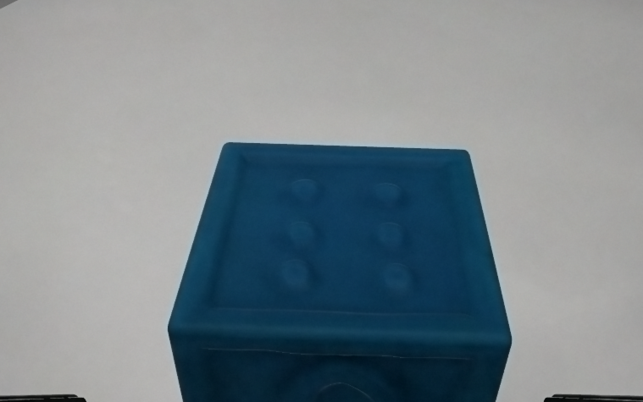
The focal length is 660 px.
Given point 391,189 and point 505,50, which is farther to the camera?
point 505,50

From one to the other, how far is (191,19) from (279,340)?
0.676 meters

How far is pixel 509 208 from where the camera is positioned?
46.5 cm

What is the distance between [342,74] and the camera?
62.3 cm

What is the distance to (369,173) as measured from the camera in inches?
5.36

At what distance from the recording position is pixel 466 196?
12.8 centimetres

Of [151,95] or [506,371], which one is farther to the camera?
[151,95]

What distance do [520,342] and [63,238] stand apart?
0.299 metres

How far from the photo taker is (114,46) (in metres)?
0.670

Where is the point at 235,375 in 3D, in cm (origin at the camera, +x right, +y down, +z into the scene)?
(-1.4, 2.9, 11.2)

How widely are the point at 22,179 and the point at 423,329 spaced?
1.505ft

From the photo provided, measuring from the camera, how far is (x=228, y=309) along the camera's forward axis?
4.18 inches

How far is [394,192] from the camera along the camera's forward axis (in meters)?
0.130

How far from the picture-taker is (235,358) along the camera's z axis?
108 mm

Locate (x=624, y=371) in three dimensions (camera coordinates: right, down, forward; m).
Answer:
(0.165, 0.092, 0.356)

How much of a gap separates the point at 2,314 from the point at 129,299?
0.072 m

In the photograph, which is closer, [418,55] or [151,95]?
[151,95]
